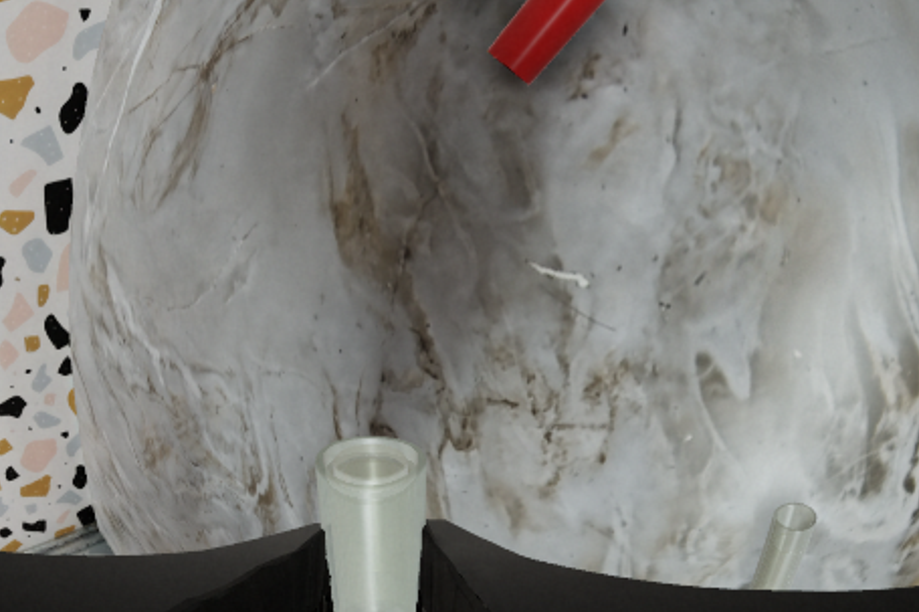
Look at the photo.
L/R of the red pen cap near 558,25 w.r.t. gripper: right
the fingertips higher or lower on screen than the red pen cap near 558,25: lower
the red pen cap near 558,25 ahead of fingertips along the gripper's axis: 2.8 centimeters
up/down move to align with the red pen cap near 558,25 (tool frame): up by 11.4 centimeters
